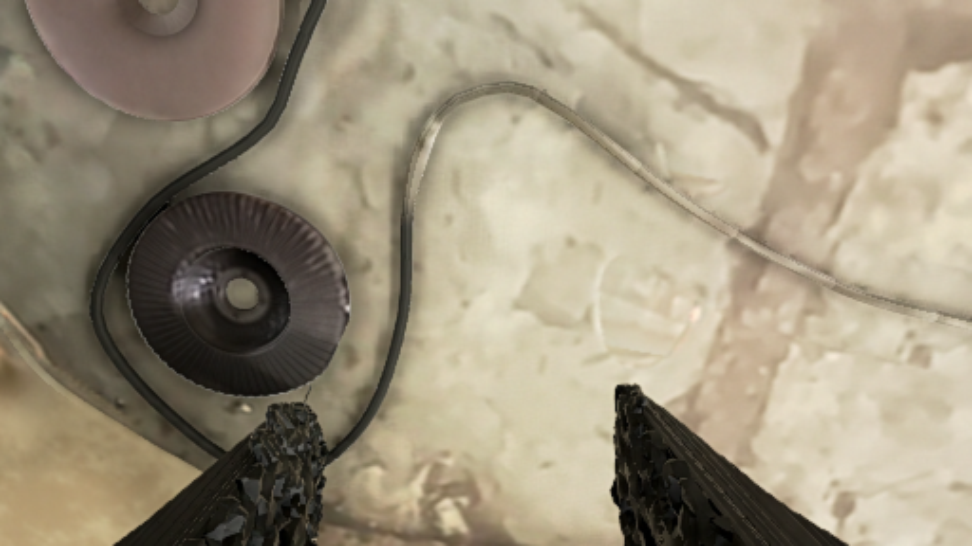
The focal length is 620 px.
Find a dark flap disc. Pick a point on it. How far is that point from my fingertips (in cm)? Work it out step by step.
Where the fingertips would meet: at (465, 425), depth ≈ 9.9 cm
Dark flap disc: at (205, 234), depth ≈ 28.3 cm
Ahead = object depth - fingertip depth = 28.3 - 9.9 = 18.4 cm
Right of the fingertips ≈ -12.5 cm
Down from the fingertips ≈ -4.2 cm
Distance = √(ahead² + right² + down²) = √(18.4² + (-12.5)² + (-4.2)²) = 22.6 cm
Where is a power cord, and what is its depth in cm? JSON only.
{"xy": [714, 220], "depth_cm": 29.4}
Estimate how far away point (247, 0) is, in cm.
26.0
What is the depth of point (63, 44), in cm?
26.4
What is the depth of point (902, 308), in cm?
30.9
